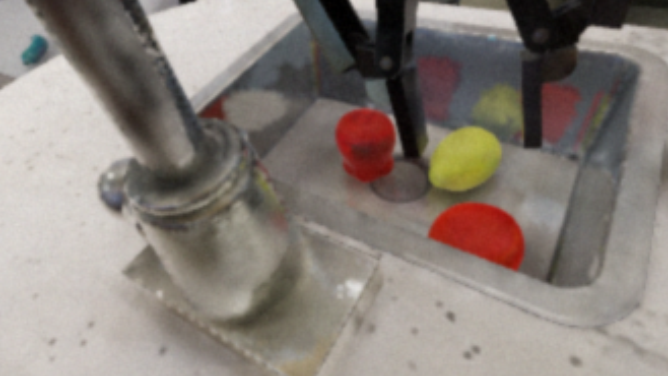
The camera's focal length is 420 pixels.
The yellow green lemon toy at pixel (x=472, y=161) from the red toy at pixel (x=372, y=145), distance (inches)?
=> 2.4 in
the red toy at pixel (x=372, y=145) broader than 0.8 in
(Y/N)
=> Y
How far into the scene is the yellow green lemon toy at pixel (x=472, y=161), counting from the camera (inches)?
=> 9.8 in
